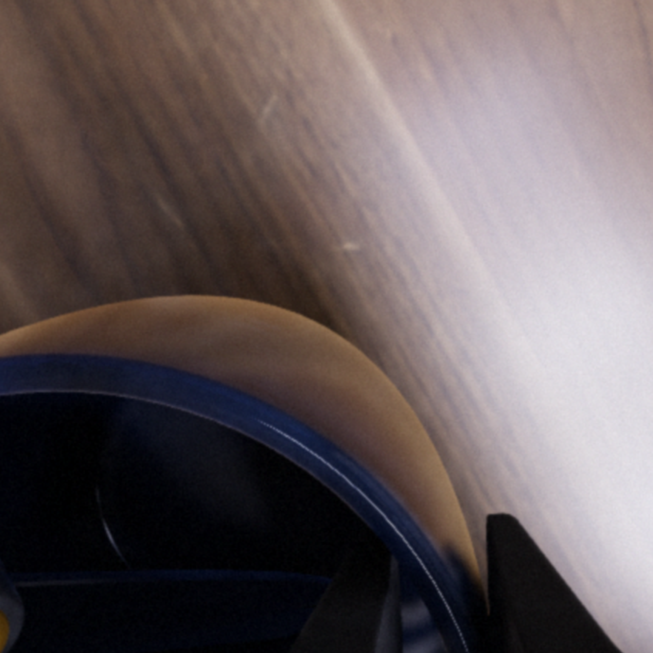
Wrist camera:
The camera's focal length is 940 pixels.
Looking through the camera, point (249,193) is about 24.1 centimeters away.
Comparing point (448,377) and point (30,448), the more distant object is point (448,377).
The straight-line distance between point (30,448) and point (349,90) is 11.8 centimeters.
